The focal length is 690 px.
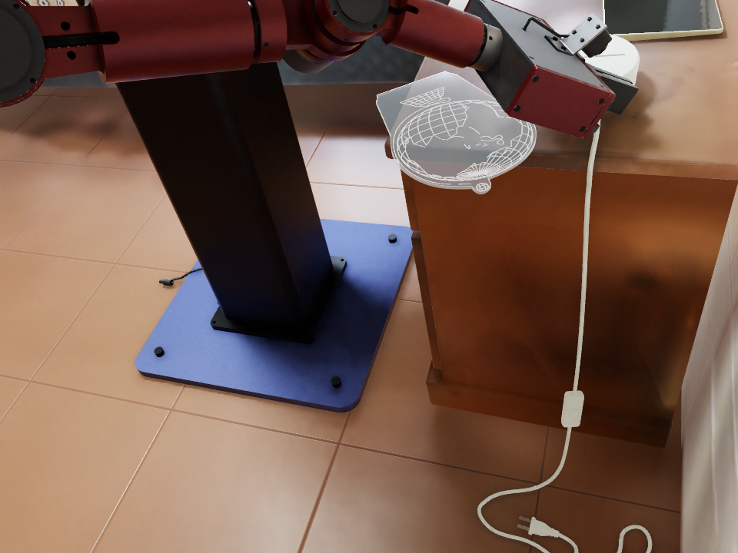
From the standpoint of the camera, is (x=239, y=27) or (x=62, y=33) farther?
(x=239, y=27)

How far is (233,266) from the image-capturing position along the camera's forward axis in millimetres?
1104

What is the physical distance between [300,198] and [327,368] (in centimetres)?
28.1

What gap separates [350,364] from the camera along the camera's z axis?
1133 millimetres

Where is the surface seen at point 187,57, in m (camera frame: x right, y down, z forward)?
(-0.134, -0.162, 0.506)

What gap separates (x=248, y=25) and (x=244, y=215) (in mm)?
506

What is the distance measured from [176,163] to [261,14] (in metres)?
0.482

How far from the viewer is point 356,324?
119.1cm

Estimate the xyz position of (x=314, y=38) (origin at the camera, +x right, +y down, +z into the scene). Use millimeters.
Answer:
(-45, -194, 561)

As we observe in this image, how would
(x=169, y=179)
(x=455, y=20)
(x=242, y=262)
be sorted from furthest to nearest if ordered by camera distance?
(x=242, y=262)
(x=169, y=179)
(x=455, y=20)

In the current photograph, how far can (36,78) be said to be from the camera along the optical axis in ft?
1.569

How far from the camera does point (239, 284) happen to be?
113.7cm

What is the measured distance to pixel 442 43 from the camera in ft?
1.825

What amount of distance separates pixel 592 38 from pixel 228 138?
0.485 metres

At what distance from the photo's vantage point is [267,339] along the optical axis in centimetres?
119.9

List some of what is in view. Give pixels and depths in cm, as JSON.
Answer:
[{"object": "white lamp cord", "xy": [576, 399], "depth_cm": 83.6}, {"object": "clear acrylic globe plate", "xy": [462, 126], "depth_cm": 69.6}]

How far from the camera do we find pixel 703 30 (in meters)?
0.738

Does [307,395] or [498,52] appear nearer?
[498,52]
